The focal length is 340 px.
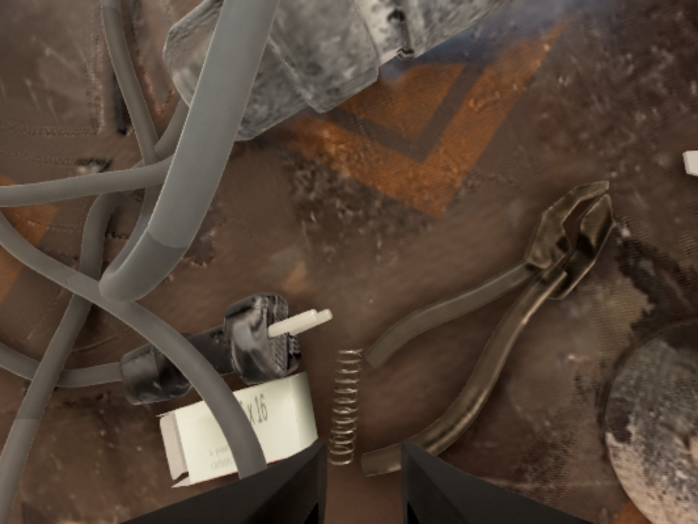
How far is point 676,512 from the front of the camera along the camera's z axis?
0.114 m

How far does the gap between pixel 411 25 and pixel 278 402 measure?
0.474ft

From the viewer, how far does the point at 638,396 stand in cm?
12.0

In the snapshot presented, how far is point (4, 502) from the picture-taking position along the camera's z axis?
0.465 feet

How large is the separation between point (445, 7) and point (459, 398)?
0.138 meters

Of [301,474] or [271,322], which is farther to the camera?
[271,322]

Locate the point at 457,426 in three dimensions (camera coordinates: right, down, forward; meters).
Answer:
(0.041, 0.061, 0.125)

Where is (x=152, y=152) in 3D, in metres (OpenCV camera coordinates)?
(-0.093, -0.052, 0.171)

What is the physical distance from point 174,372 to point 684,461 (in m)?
0.192

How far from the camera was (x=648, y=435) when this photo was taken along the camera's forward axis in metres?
0.118

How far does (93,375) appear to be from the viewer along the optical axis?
0.554ft

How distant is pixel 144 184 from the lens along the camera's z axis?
15.3cm

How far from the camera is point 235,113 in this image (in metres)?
0.064

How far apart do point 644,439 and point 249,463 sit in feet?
0.457

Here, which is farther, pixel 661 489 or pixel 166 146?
pixel 166 146

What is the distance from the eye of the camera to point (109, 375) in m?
0.165

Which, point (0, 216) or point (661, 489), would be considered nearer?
point (661, 489)

